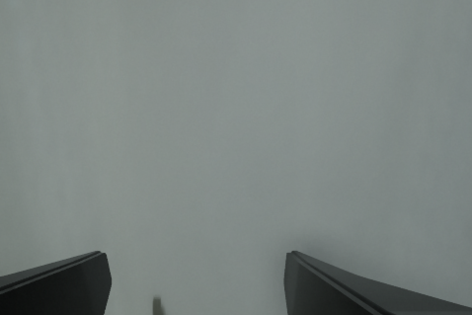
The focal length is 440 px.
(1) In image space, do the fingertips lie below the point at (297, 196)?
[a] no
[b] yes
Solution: [b]
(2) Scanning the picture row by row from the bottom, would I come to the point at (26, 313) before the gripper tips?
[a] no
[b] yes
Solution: [b]
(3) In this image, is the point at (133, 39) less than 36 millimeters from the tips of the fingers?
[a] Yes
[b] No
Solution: [b]
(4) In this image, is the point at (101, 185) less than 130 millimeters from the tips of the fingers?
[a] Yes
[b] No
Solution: [a]
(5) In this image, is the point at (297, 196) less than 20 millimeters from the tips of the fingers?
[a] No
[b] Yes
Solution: [a]
